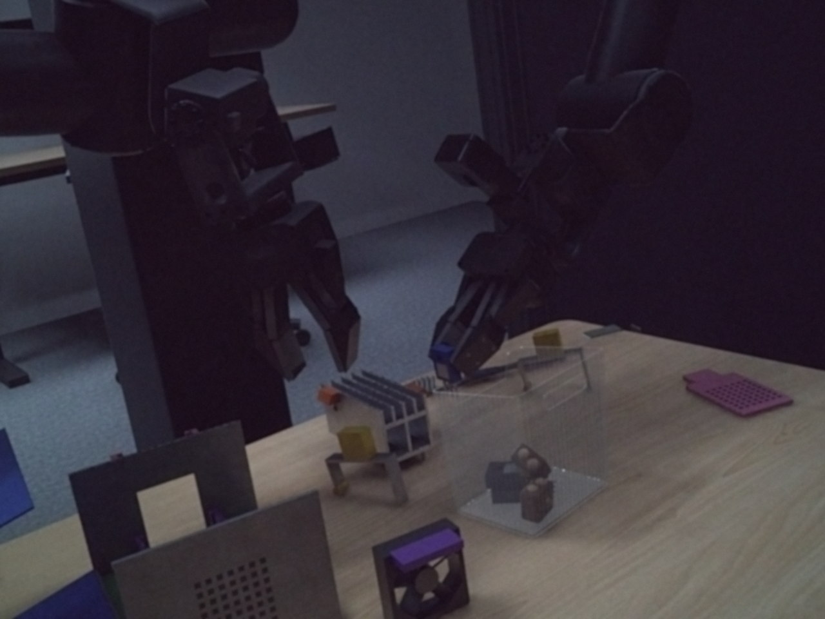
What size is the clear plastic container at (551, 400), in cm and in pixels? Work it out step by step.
Physical span ≈ 12.9 cm
Opposite edges: (443, 445), (607, 439)
Span in the image = √((607 - 443)² + (445 - 439)²) = 164 px
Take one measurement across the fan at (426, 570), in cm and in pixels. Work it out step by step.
Physical span ≈ 5.9 cm
Opposite edges: (377, 579), (464, 564)
Span in the image = √((464 - 377)² + (579 - 564)²) = 88 px
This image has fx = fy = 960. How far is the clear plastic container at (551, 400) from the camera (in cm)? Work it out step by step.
Depth = focal length × physical span / span in the image = 960 × 12.9 / 164 = 75.5 cm
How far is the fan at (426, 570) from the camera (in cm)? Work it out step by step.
Depth = focal length × physical span / span in the image = 960 × 5.9 / 88 = 64.4 cm
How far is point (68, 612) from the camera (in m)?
0.667
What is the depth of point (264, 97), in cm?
73.4
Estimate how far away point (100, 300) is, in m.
1.185
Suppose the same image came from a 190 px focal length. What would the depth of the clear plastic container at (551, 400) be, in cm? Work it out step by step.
Depth = focal length × physical span / span in the image = 190 × 12.9 / 164 = 14.9 cm
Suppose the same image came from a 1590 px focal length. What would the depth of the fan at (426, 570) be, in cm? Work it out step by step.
Depth = focal length × physical span / span in the image = 1590 × 5.9 / 88 = 106.6 cm
